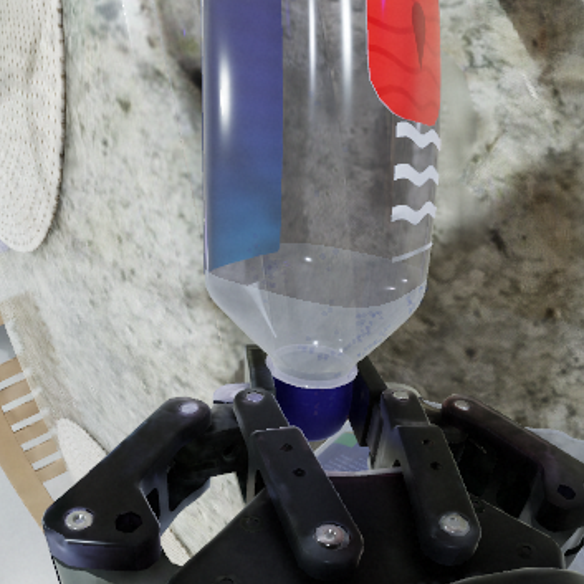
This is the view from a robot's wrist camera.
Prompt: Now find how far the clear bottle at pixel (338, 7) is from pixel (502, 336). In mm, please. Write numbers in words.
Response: one hundred ninety-four millimetres

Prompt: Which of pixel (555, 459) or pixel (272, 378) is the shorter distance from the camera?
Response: pixel (555, 459)

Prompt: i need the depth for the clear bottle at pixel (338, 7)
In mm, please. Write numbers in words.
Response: ninety millimetres

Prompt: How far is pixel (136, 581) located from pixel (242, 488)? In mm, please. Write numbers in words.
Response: fifty-one millimetres

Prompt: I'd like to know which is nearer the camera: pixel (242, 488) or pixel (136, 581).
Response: pixel (136, 581)

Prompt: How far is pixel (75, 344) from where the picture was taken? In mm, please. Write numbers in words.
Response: three hundred thirty-seven millimetres

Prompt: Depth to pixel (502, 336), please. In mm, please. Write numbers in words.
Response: two hundred thirty-two millimetres

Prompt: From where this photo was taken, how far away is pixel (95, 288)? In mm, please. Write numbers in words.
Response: two hundred sixty-four millimetres

